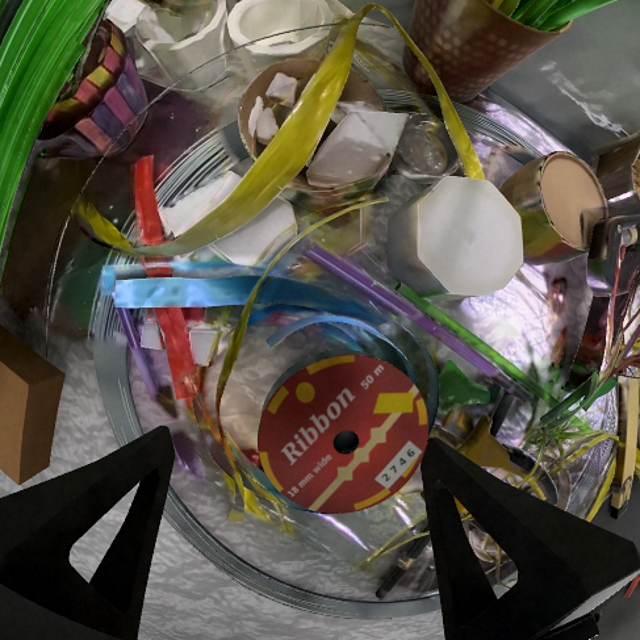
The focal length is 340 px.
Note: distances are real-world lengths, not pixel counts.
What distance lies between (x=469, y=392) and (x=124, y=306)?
0.191 m

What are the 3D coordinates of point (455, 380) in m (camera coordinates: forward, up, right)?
(0.174, -0.033, 0.074)

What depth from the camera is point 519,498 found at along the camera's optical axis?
6.1 centimetres

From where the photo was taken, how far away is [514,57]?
0.105 meters

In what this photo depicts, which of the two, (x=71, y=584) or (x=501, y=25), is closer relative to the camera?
(x=71, y=584)

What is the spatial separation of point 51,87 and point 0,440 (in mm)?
199

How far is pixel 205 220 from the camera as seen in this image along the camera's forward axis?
0.149 meters

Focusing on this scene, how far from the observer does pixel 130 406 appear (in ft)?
0.560

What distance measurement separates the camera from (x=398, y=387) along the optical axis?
0.473 feet

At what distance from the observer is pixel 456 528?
3.35 inches

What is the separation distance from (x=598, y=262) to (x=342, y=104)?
144mm

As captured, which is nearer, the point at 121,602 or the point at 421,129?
the point at 121,602

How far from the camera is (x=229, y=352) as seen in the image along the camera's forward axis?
0.145 metres

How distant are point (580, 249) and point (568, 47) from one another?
123 mm

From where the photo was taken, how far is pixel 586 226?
0.137 metres

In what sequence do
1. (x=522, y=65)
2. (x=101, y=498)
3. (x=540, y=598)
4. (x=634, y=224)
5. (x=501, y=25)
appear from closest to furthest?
(x=540, y=598) → (x=101, y=498) → (x=501, y=25) → (x=634, y=224) → (x=522, y=65)

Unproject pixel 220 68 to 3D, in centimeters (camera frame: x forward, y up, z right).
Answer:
(15.9, 15.0, -5.9)
